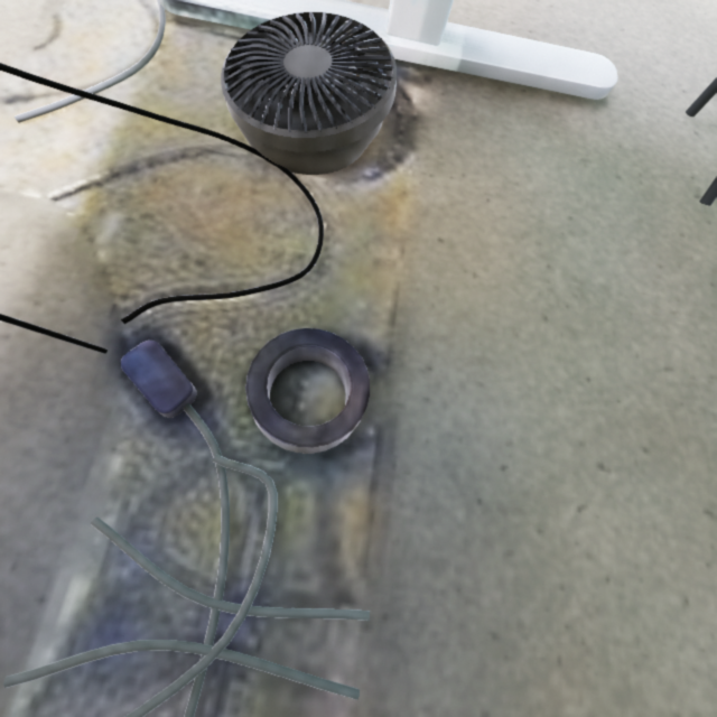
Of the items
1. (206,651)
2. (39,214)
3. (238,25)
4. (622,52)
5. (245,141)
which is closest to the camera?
(206,651)

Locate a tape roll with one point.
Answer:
(287, 342)

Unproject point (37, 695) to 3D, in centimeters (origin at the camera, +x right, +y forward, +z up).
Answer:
(-25.8, 35.8, -27.1)

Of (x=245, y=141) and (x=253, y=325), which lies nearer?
(x=253, y=325)

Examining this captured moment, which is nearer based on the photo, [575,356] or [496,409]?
[496,409]

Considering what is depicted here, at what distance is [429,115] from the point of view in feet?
2.069

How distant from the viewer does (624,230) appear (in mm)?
606

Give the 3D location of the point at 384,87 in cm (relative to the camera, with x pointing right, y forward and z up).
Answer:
(3.0, 51.0, 30.9)

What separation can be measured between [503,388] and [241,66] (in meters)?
0.496

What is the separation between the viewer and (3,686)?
358mm

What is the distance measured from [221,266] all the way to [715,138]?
30.40 inches

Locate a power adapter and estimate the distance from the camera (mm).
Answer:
(148, 370), 432 mm

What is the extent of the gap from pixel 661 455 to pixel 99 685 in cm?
59.0

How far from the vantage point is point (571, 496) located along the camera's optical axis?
471mm

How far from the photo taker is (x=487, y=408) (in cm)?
49.2

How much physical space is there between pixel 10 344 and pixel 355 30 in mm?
524

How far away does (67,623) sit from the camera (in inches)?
14.84

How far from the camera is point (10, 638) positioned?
0.369 metres

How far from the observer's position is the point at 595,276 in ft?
1.879

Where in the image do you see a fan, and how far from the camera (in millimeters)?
(297, 104), 533 millimeters
